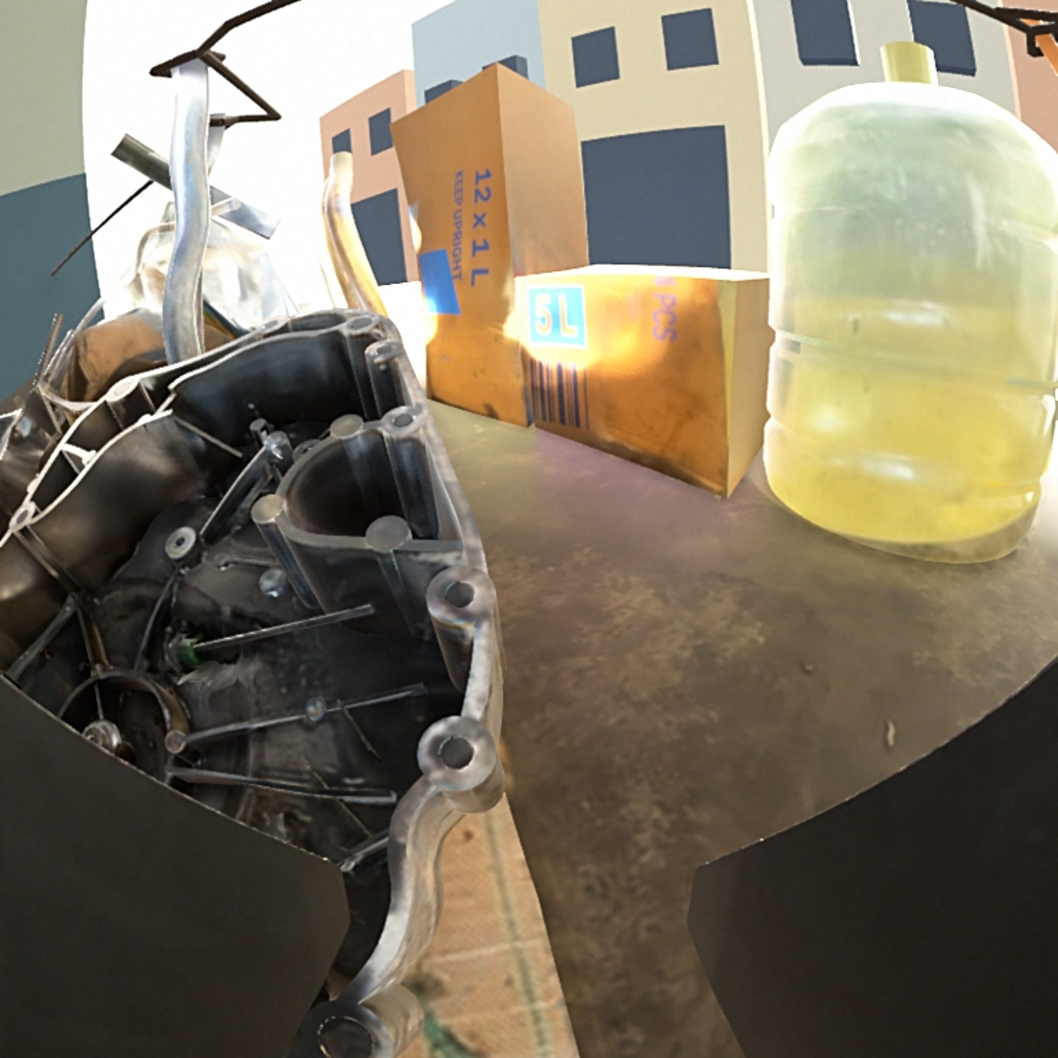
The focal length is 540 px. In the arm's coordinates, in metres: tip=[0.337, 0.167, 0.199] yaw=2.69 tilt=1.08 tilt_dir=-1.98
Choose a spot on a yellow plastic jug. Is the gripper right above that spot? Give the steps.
Yellow plastic jug: pixel (876, 398)
Where the gripper would land: (554, 1032)
Gap right in the image ≈ 0.280 m
Gap up in the image ≈ 0.336 m
Image right, in the arm's axes = (cos(yaw), sin(yaw)) = (cos(2.69), sin(2.69)) = (-0.900, 0.436)
Image up, in the arm's axes = (-sin(yaw), cos(yaw)) = (-0.436, -0.900)
Move = gap right · image right + gap up · image up = 0.280 · (-0.900, 0.436) + 0.336 · (-0.436, -0.900) = (-0.398, -0.180) m
Target = tip + move = (0.337, 0.167) + (-0.398, -0.180) = (-0.061, -0.013) m
Length of the move = √((-0.398)² + (-0.180)²) = 0.437 m
Lined up (within 0.02 m)? 0.437 ≥ 0.02, so no
